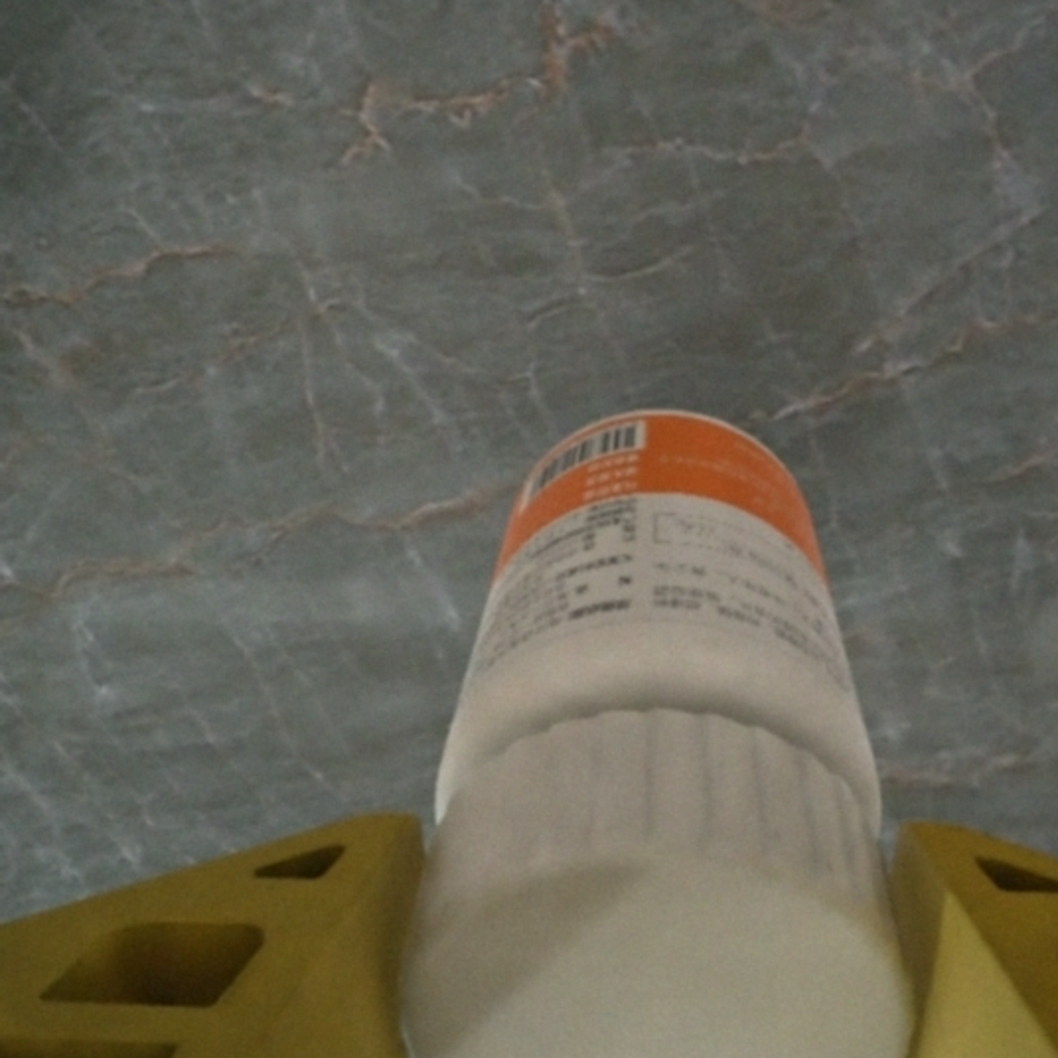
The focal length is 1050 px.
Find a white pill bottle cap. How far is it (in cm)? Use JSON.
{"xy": [683, 906], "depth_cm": 7.6}
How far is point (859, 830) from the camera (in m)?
0.086
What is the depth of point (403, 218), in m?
0.173
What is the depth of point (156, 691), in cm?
22.1
